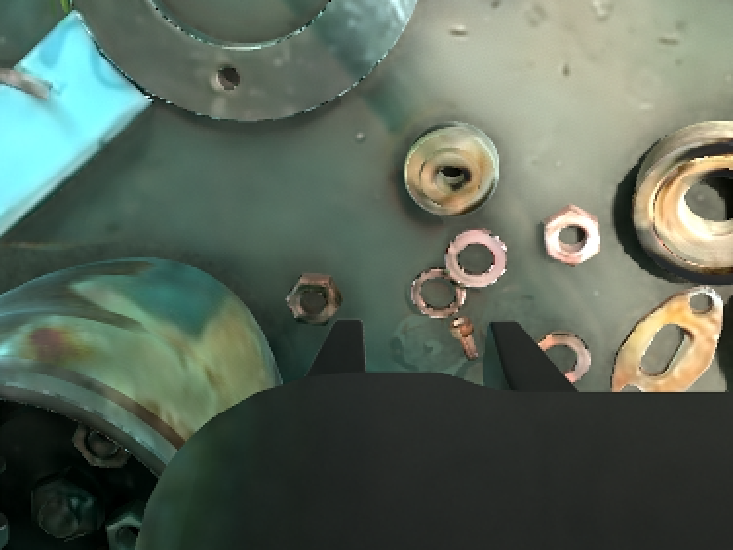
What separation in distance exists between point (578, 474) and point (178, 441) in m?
0.165

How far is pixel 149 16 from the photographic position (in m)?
0.231

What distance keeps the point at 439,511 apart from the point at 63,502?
0.208m

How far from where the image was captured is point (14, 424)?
0.757ft

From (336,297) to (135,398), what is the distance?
0.070 m

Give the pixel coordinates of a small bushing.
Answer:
(462,190)

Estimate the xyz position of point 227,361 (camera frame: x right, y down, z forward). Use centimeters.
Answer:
(-3.0, 1.9, 23.1)

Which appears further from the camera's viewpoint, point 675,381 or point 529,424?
point 675,381

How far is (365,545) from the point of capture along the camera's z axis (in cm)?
3.4

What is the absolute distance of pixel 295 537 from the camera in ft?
0.114

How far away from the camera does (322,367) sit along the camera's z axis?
14.2 centimetres

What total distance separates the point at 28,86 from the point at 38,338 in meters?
0.068

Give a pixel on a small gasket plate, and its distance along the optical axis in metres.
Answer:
(687, 365), 0.251 metres

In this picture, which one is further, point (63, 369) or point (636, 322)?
point (636, 322)

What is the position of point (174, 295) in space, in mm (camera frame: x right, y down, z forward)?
(-43, 5, 238)

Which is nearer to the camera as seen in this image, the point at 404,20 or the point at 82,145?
the point at 404,20

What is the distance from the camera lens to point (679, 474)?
0.039m

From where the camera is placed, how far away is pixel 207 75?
0.235 m

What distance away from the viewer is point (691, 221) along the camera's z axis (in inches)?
9.18
